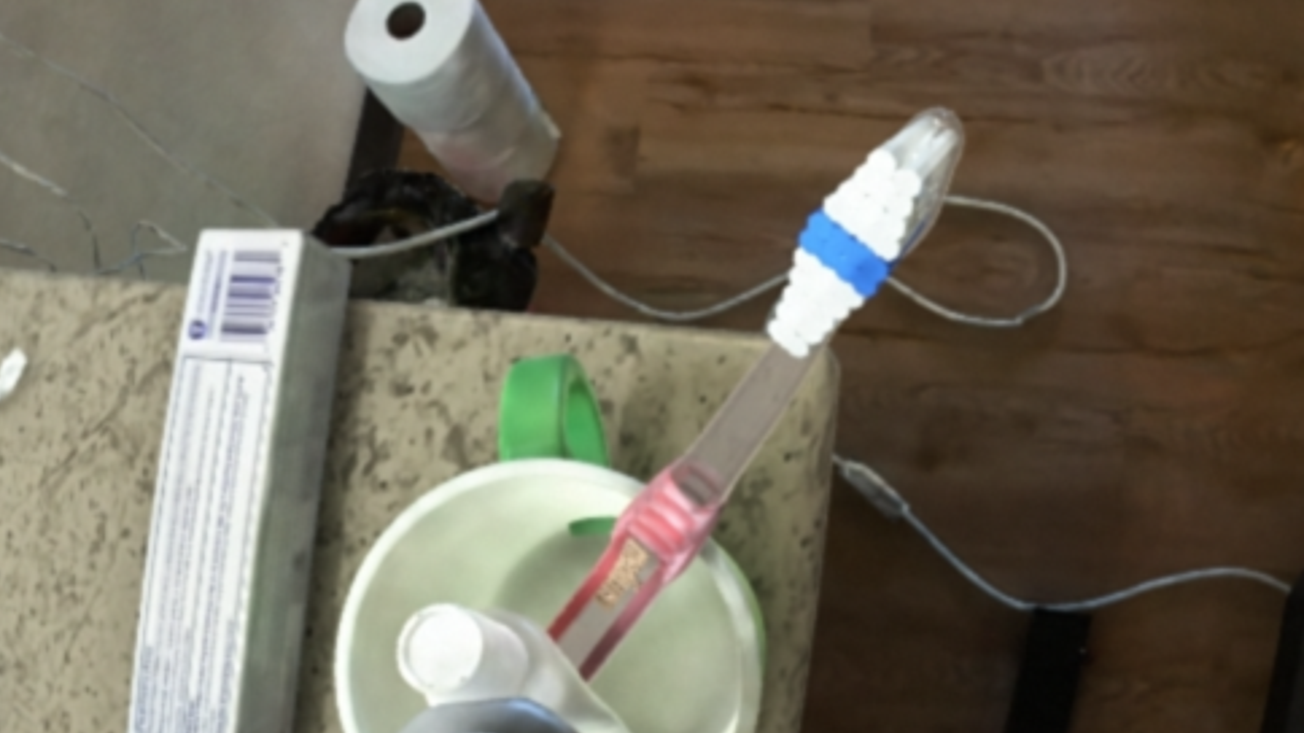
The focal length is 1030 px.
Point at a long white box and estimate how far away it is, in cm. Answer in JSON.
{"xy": [254, 537], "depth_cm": 24.9}
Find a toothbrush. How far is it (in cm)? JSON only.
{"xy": [674, 524], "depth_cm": 14.9}
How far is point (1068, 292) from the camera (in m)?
1.032
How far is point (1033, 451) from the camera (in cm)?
99.7
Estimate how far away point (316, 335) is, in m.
0.278
